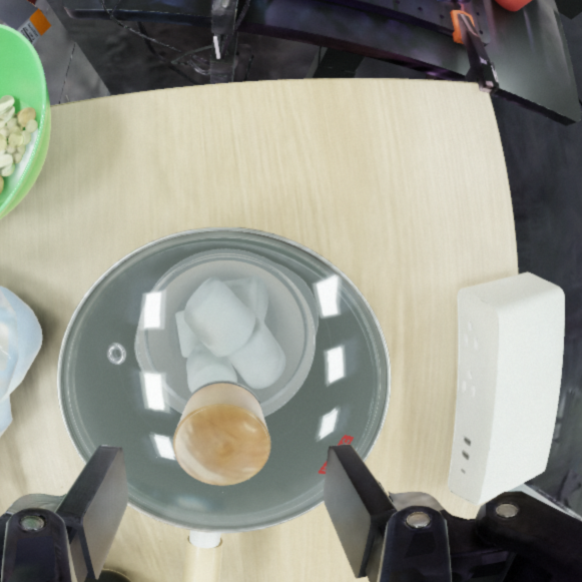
Let me know the depth of the white power socket box @ (496, 429). (Unit: cm) Format: JSON
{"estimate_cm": 24.5}
is the spot at pixel (191, 553) behind the spot at pixel (229, 388) depth-wise
Format: JSON
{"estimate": true}
What's the camera's distance to the spot at pixel (545, 361) in cm? Format: JSON
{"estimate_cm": 24.7}
What depth would a depth sensor at the camera report for the glass pot lid @ (261, 401) in cm? Format: JSON
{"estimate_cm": 16.2}
Which is nearer to us in this shot, the spot at pixel (19, 363) or the spot at pixel (553, 346)? Format: JSON
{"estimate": "spot at pixel (19, 363)"}
distance camera the spot at pixel (24, 172)
(Unit: cm) Format: JSON
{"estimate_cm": 16.2}
How far off is the glass pot lid @ (261, 401) from the spot at pixel (191, 553) in cm? Format: JSON
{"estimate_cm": 13.2}
Tell me if the spot at pixel (253, 465) is beyond 24 cm from the camera. Format: JSON
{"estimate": false}
